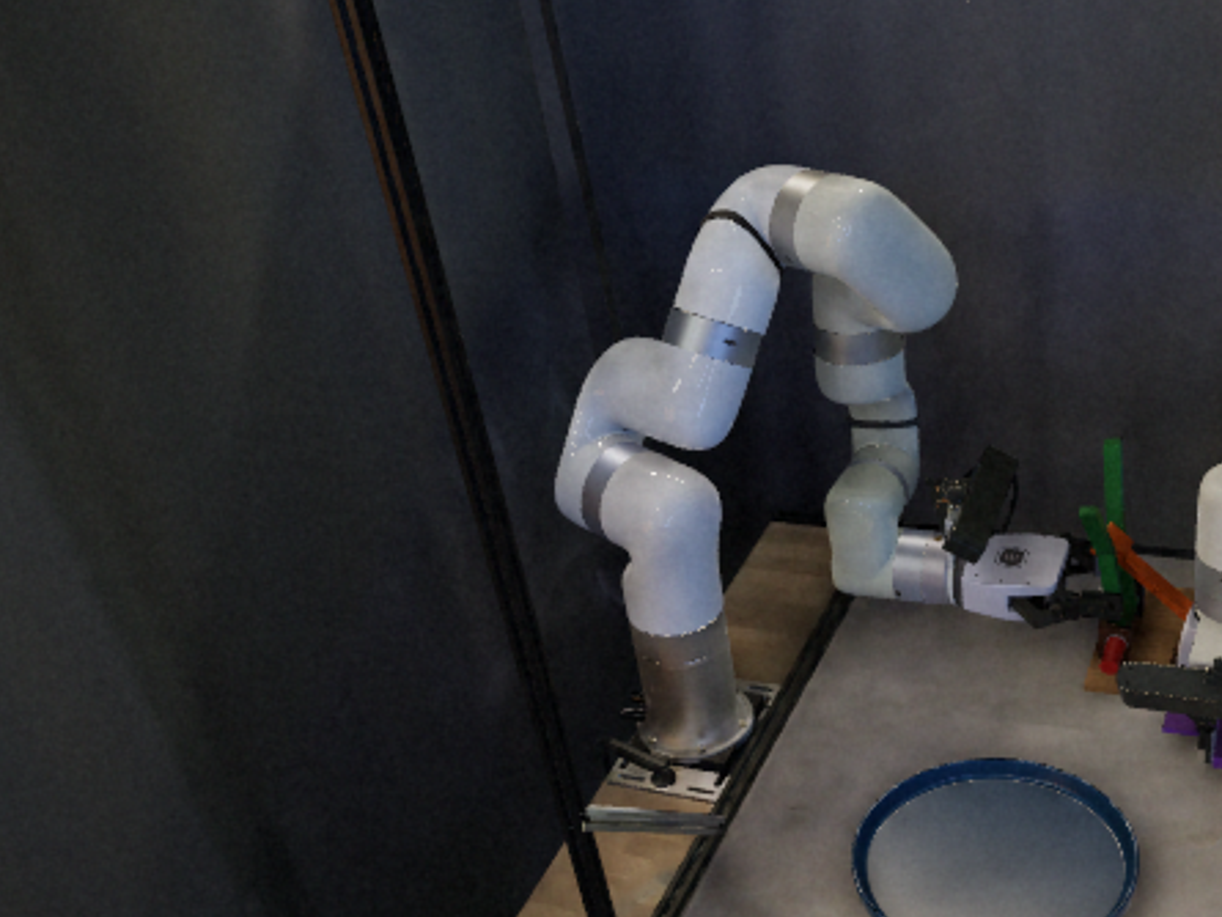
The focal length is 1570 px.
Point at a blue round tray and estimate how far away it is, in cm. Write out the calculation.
Position in the image: (987, 852)
Edge pixels: (851, 864), (1139, 864)
Span in the image = 1139 - 851 = 288 px
Physical span ≈ 25.3 cm
Distance from the camera = focal length × physical span / span in the image = 1570 × 25.3 / 288 = 137.9 cm
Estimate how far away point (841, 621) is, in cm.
177.4
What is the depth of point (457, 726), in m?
2.007
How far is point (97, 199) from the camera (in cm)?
138.7
